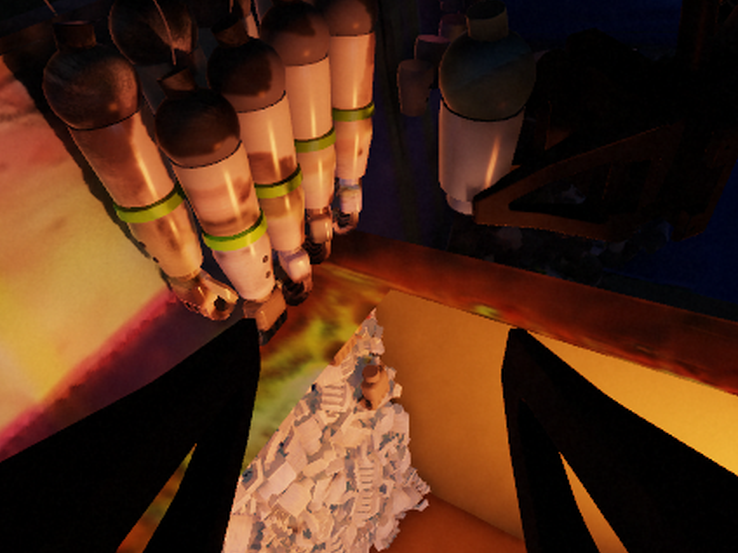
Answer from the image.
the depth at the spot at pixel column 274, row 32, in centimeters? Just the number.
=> 26.2
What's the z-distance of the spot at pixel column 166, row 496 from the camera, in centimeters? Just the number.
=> 27.5
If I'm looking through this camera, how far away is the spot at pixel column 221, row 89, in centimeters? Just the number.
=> 24.0
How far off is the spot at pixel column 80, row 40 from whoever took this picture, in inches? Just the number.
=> 8.1
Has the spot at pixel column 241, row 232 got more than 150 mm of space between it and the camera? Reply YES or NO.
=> YES
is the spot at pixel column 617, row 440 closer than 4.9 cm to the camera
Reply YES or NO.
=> NO
